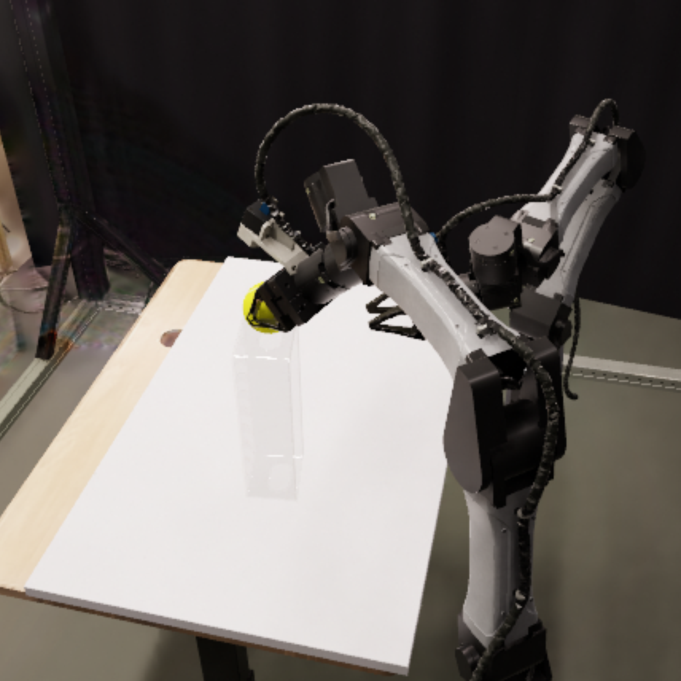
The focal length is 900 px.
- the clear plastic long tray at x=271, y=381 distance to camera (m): 1.13
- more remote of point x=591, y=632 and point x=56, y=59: point x=56, y=59
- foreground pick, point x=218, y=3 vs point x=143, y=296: point x=218, y=3
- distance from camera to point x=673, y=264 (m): 2.62
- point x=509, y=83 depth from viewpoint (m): 2.46
